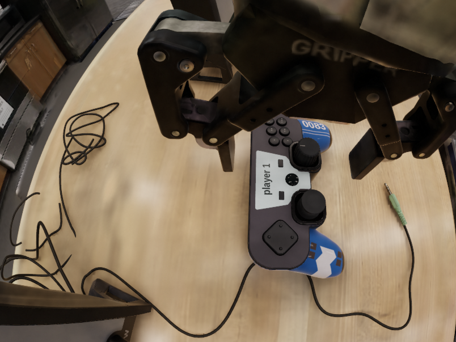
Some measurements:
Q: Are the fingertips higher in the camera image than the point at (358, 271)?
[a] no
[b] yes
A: b
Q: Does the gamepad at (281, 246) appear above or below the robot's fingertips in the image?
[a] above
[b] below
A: b
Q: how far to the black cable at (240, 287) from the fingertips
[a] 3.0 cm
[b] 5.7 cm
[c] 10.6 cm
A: c
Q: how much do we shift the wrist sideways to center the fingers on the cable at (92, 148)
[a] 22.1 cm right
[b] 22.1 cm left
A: b
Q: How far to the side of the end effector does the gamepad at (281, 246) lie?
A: 0.9 cm left
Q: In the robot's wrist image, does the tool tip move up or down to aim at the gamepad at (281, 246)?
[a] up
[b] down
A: b
